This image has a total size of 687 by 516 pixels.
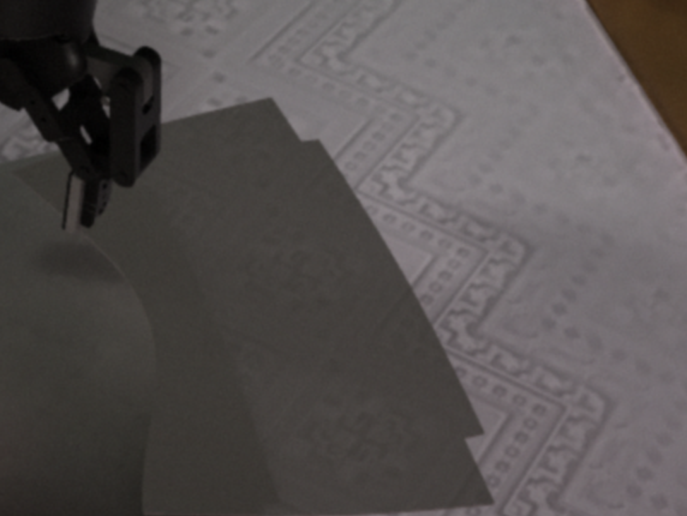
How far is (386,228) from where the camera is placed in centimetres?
90.6

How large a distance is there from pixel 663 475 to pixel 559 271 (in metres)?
0.14

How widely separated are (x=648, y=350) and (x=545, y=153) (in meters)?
0.15

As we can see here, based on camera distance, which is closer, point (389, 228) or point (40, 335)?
point (40, 335)

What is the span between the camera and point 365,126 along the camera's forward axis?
3.154ft

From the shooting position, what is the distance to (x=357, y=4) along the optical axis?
40.95 inches

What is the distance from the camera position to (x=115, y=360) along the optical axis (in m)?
0.80

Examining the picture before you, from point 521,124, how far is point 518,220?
0.08 m

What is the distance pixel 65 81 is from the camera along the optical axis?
0.70 m

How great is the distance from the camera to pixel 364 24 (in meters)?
1.03

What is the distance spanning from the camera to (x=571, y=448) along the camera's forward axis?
0.82m

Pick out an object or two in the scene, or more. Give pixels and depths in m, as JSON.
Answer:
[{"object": "grey curved flat panel", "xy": [254, 256], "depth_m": 0.864}]

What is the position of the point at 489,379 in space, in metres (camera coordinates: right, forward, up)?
(0.074, 0.845, -0.062)

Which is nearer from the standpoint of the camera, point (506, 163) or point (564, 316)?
point (564, 316)

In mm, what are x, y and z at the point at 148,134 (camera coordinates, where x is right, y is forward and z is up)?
(-85, 727, 54)

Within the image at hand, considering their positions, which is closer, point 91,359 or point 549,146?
point 91,359

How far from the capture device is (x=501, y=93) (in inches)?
39.68

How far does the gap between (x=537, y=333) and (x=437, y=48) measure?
0.759ft
